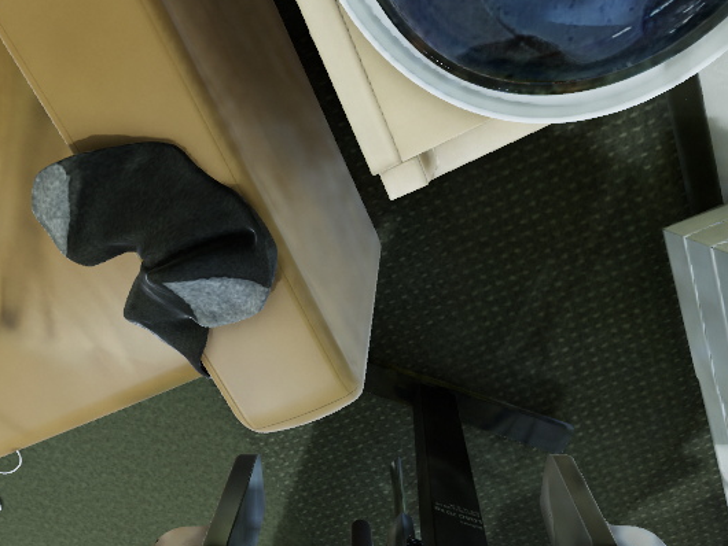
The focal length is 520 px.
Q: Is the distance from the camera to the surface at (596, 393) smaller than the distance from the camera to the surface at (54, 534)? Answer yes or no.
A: yes
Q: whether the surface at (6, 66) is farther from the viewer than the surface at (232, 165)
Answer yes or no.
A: yes
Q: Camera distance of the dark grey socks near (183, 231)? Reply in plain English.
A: The distance between the camera and the dark grey socks near (183, 231) comes out to 35.3cm.
